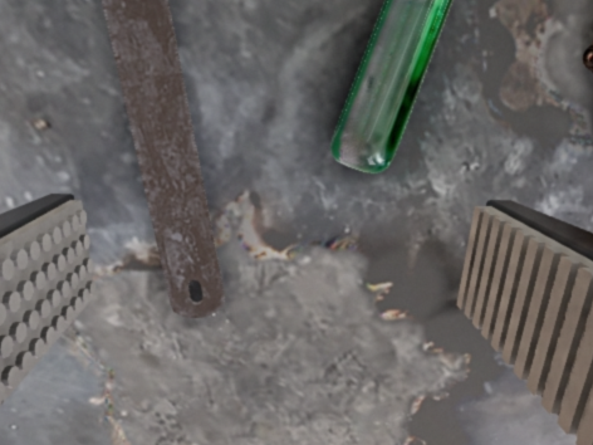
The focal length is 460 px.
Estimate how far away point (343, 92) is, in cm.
18.2
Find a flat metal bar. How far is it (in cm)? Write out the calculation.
Location: (128, 18)
Edge pixels: (128, 115), (187, 101)
Apparent size = √((187 - 128)² + (115 - 101)²) = 61 px
Actual size ≈ 2.5 cm
Distance = focal length · actual size / apparent size = 460 · 2.5 / 61 = 18.9 cm
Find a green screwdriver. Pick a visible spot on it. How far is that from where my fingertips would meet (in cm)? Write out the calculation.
Where the fingertips would meet: at (276, 237), depth ≈ 10.6 cm
Green screwdriver: at (383, 115), depth ≈ 16.0 cm
Ahead = object depth - fingertip depth = 16.0 - 10.6 = 5.4 cm
Right of the fingertips ≈ 4.0 cm
Down from the fingertips ≈ -4.7 cm
Straight-line distance = √(ahead² + right² + down²) = √(5.4² + 4.0² + (-4.7)²) = 8.2 cm
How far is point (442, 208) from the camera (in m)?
0.196
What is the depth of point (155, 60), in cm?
17.7
